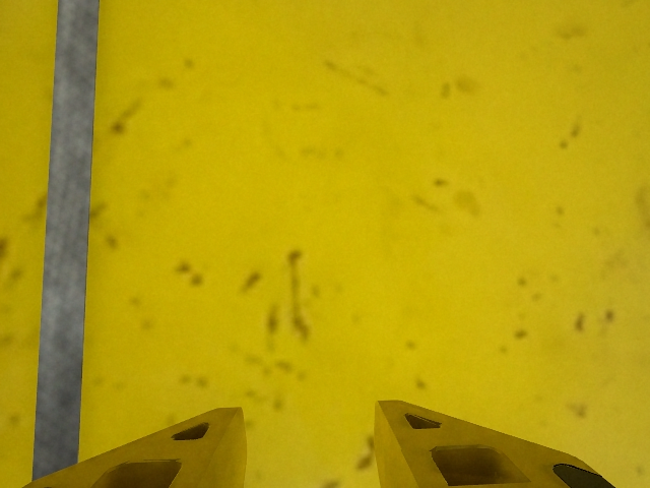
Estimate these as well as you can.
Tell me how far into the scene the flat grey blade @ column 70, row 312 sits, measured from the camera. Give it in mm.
Roughly 131 mm from the viewpoint.

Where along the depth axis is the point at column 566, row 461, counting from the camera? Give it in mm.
I'd say 61 mm.

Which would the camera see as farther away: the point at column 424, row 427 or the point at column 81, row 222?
That would be the point at column 81, row 222.

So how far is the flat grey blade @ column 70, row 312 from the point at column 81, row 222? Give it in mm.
Roughly 28 mm.

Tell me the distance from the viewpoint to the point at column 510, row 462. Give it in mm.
62 mm from the camera.

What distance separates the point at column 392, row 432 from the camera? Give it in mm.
The camera is 72 mm from the point at column 392, row 432.

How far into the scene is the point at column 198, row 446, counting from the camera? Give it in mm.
That's 69 mm.

